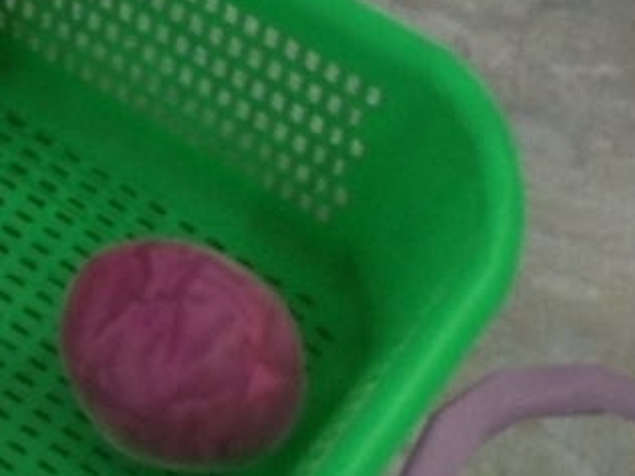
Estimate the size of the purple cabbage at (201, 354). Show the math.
Real size ≈ 7.4 cm
Endpoints: (60, 354), (304, 354)
Apparent size = 304 - 60 = 244 px
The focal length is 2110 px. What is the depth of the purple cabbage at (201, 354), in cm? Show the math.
Depth = focal length · real size / apparent size = 2110 · 7.4 / 244 = 64.0 cm
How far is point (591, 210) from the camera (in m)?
0.71
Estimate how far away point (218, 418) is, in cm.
61.6
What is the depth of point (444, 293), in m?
0.59
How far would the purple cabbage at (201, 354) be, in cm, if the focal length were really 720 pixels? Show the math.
Depth = focal length · real size / apparent size = 720 · 7.4 / 244 = 21.8 cm
